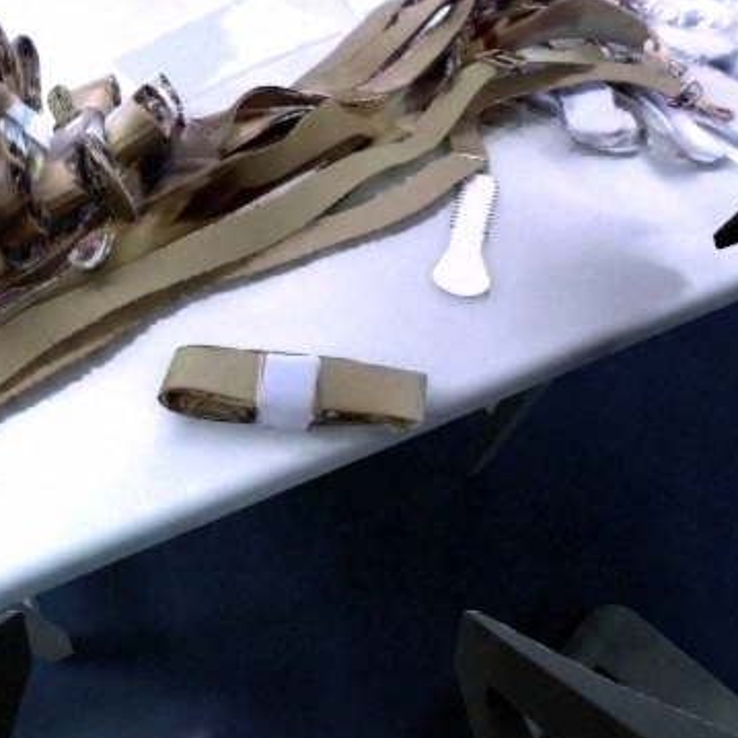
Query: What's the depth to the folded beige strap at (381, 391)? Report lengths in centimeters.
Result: roughly 40.9 cm
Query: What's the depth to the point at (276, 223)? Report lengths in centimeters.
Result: roughly 52.1 cm
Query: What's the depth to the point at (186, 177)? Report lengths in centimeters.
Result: roughly 50.3 cm
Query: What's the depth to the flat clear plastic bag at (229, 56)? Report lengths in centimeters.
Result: roughly 72.3 cm
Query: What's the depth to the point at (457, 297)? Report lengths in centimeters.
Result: roughly 52.1 cm
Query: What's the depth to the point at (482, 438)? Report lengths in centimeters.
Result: roughly 123.9 cm
